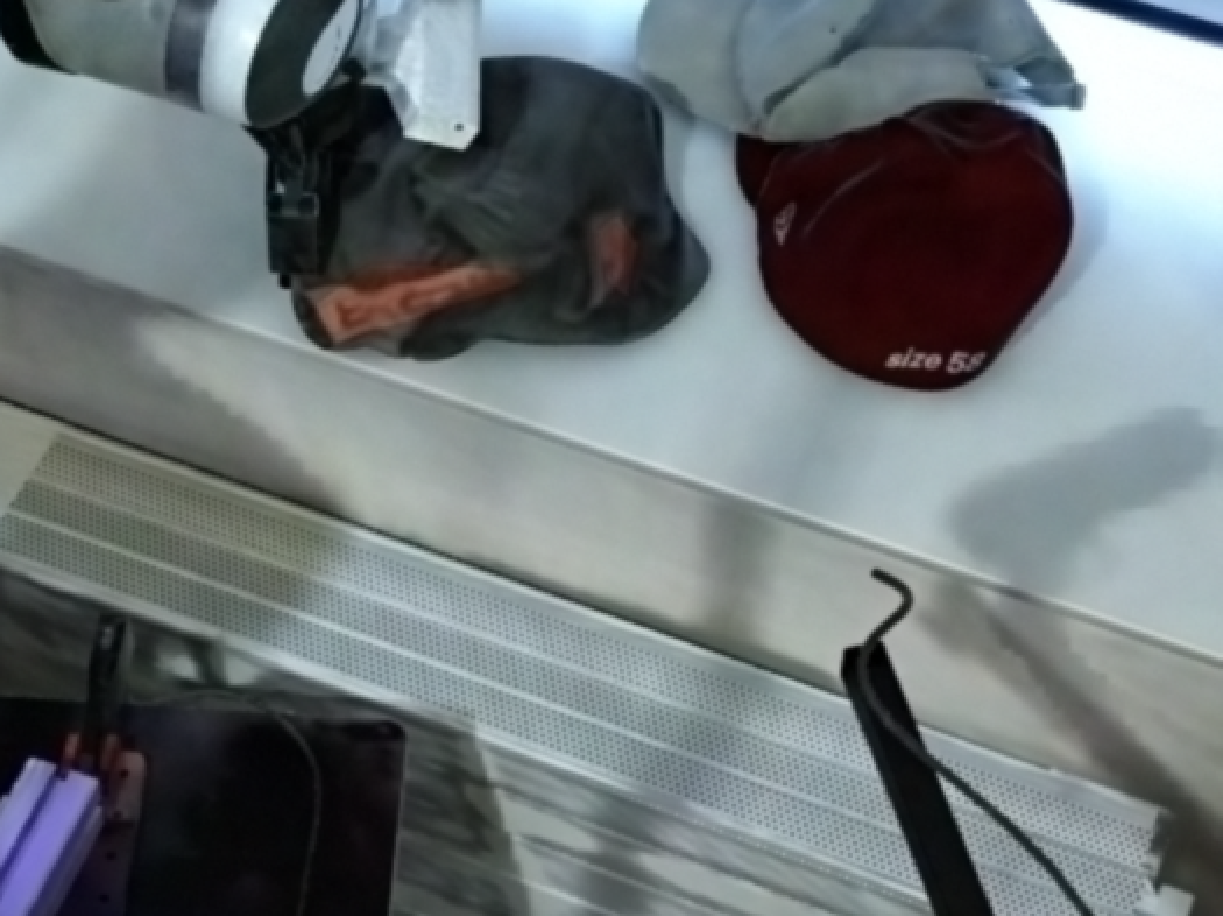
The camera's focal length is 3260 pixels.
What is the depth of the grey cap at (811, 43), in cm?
204.3
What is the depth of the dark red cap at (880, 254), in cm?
195.6
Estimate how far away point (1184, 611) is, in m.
1.807
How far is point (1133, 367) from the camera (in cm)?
192.6
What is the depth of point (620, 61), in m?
2.092
